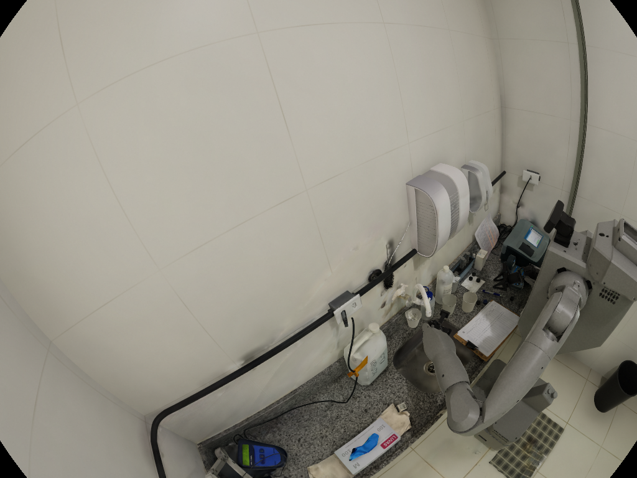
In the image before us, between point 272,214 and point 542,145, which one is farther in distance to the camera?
point 542,145

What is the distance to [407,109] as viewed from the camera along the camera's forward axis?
0.80 m

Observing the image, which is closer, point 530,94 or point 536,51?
point 536,51

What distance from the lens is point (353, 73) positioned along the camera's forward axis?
645mm

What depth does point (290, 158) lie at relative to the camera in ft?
2.12

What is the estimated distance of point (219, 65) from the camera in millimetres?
465

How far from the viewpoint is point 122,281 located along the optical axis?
507 millimetres

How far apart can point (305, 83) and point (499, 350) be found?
2.33m

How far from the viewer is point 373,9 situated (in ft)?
1.92

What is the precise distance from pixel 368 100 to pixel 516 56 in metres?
1.19

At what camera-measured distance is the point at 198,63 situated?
1.436ft

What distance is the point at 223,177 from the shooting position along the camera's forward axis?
0.57m

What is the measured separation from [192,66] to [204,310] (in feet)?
2.03

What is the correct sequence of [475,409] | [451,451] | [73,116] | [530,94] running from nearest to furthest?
[73,116] < [475,409] < [530,94] < [451,451]

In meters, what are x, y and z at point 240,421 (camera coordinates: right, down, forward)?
(-0.342, 0.800, 0.907)

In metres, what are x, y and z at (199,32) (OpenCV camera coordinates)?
(-0.264, -0.461, 0.406)

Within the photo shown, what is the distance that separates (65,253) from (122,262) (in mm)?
160
